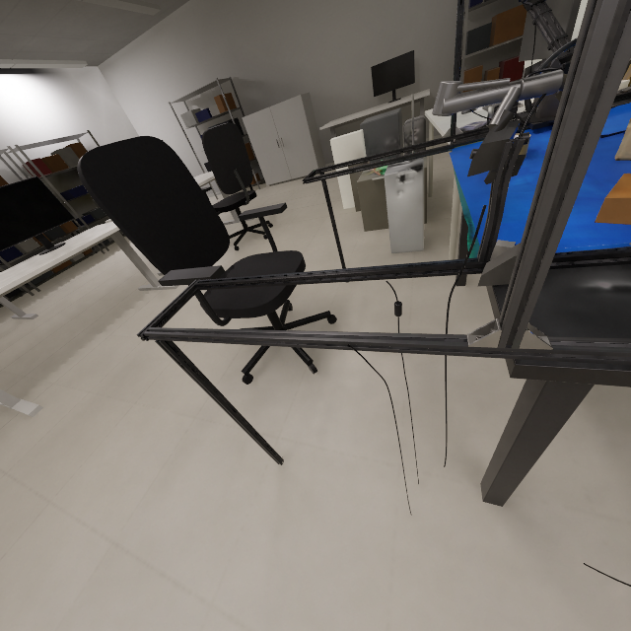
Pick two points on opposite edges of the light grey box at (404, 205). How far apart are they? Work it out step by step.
Real size ≈ 23.6 cm
Edges: (386, 205), (423, 205)
Size in the image = 423 - 386 = 37 px
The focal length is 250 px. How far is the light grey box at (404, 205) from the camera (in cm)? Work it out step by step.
Distance = focal length × real size / size in the image = 250 × 23.6 / 37 = 159.5 cm
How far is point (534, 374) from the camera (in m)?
0.29
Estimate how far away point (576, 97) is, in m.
0.14
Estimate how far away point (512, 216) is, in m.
0.52
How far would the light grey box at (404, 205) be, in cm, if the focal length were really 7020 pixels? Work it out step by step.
Distance = focal length × real size / size in the image = 7020 × 23.6 / 37 = 4477.6 cm
